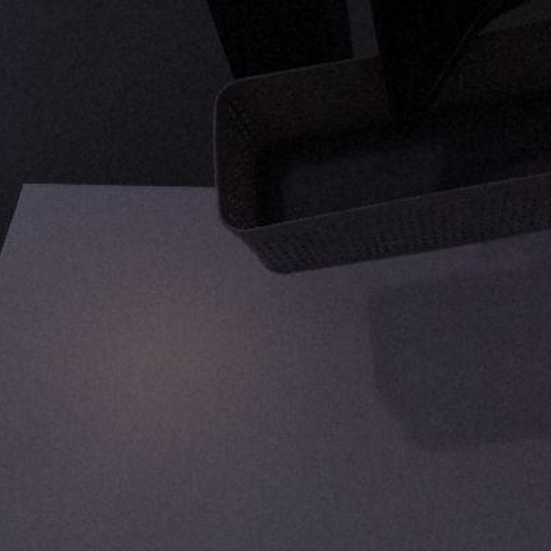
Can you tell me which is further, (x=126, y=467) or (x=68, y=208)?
(x=68, y=208)

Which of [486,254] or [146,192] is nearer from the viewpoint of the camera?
[486,254]

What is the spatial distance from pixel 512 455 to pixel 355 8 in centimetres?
143.8

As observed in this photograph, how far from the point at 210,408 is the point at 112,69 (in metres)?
1.379

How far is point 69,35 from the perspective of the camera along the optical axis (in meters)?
1.774

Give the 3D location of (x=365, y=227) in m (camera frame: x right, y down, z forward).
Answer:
(0.045, -0.024, 0.342)

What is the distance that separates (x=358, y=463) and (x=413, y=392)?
0.202 feet

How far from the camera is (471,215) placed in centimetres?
33.9

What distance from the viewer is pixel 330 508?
45.3 cm

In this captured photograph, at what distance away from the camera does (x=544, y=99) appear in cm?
39.2

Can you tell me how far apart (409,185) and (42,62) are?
5.139 ft

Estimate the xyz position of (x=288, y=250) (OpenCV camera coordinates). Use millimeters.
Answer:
(8, -13, 360)

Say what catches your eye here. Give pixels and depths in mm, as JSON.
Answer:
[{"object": "grey plastic basket", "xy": [362, 180], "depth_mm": 400}]

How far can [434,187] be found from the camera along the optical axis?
0.386 m

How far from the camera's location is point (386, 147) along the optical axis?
1.329 feet

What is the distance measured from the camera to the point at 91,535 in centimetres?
47.7

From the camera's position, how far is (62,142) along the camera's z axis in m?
1.630

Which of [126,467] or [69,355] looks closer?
[126,467]
